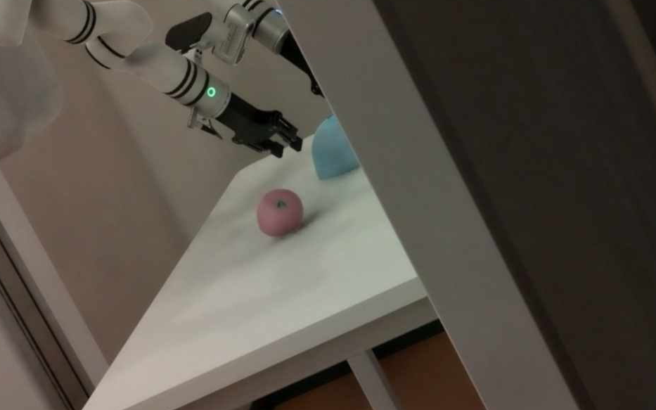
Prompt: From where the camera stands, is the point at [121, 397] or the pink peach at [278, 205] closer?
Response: The point at [121, 397]

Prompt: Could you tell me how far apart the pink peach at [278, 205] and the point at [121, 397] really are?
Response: 0.5 meters

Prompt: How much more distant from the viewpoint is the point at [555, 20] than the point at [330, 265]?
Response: 0.4 meters

